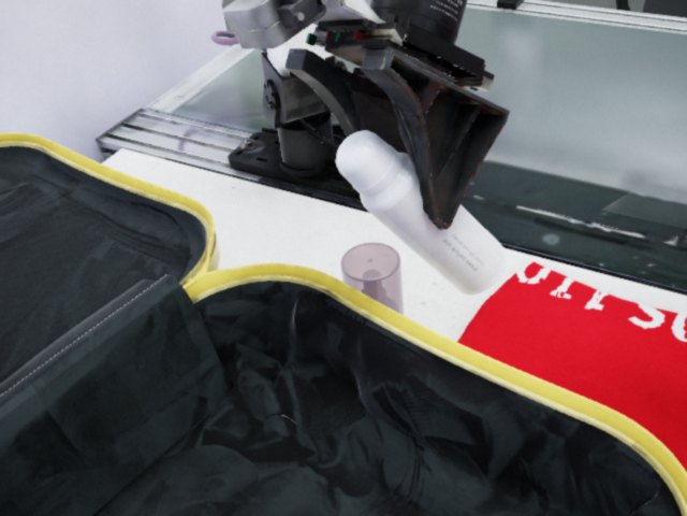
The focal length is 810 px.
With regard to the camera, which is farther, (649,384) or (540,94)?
(540,94)

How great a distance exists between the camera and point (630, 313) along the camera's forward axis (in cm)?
70.6

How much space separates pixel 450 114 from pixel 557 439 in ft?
0.703

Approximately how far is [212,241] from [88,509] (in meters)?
0.216

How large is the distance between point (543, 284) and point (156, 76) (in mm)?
668

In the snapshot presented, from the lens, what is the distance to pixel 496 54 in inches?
44.91

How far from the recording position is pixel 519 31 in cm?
119.1

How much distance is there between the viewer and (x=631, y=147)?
92.4 centimetres

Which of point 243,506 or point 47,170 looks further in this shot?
point 47,170

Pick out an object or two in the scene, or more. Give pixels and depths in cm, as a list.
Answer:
- white bottle (473, 270): 53.4 cm

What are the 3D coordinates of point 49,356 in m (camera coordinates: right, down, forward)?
(-0.211, 0.071, 0.580)

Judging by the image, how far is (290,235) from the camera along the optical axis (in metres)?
0.861

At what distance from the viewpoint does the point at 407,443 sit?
575mm

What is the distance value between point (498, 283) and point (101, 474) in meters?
0.400

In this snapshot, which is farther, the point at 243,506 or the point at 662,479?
the point at 243,506

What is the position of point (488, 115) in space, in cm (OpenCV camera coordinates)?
(8.9, -8.7, 49.1)

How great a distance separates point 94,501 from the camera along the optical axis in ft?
1.851

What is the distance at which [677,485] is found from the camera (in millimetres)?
456
